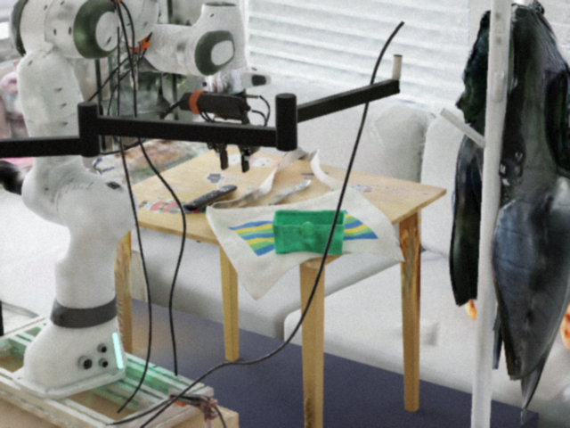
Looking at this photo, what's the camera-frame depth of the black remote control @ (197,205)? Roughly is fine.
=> 3.3m.
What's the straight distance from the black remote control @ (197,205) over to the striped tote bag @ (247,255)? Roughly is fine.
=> 0.3m.
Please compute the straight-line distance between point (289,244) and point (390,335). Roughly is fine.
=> 1.0m.
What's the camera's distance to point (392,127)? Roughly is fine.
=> 4.5m.
